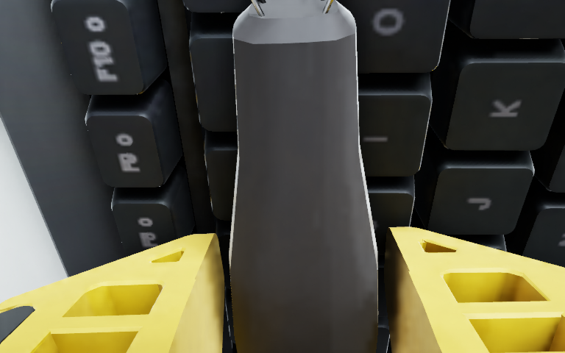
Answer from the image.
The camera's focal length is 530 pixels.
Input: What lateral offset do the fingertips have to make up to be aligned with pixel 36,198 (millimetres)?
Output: left: 51
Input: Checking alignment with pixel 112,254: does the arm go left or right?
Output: left
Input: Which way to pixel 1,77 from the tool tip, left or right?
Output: left
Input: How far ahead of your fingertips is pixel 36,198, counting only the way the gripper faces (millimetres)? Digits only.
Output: 7
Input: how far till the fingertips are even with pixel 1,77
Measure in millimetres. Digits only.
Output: 6
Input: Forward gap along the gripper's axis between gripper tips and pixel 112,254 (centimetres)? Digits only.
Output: 0.8
